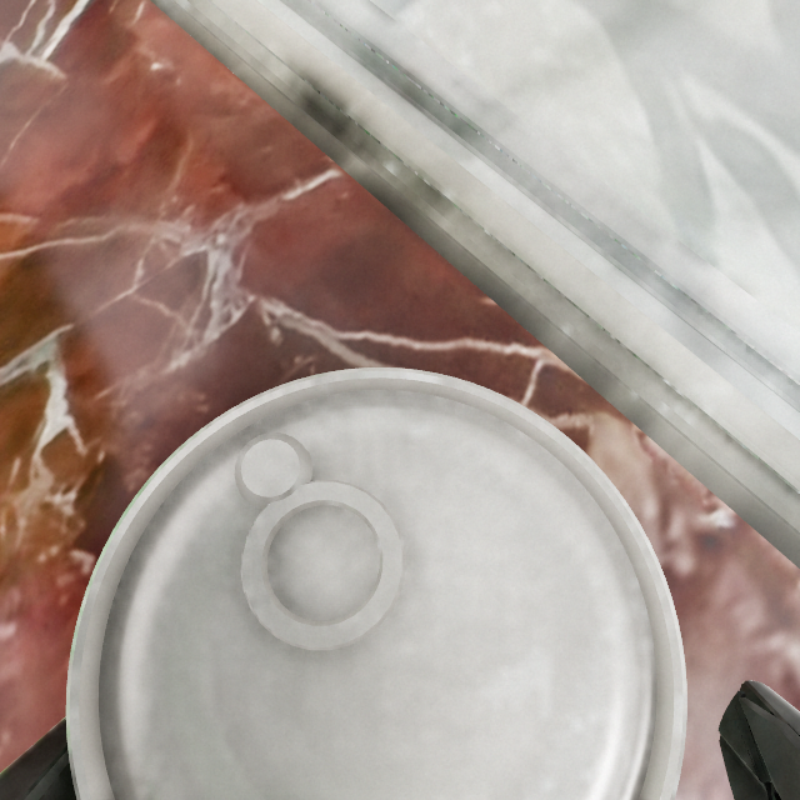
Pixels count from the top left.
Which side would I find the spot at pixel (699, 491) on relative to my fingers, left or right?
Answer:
Right.
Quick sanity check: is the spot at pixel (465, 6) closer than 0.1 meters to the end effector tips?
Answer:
No.
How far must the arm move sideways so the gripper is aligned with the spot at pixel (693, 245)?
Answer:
0.092 meters to the right.
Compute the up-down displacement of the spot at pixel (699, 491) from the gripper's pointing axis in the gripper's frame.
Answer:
0.006 meters up.
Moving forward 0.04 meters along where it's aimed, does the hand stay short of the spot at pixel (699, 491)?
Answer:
Yes.
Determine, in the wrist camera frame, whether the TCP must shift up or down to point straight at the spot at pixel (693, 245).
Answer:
Up.
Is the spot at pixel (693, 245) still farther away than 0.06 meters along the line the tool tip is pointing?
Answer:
Yes.
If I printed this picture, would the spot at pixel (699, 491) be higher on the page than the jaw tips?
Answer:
Yes.
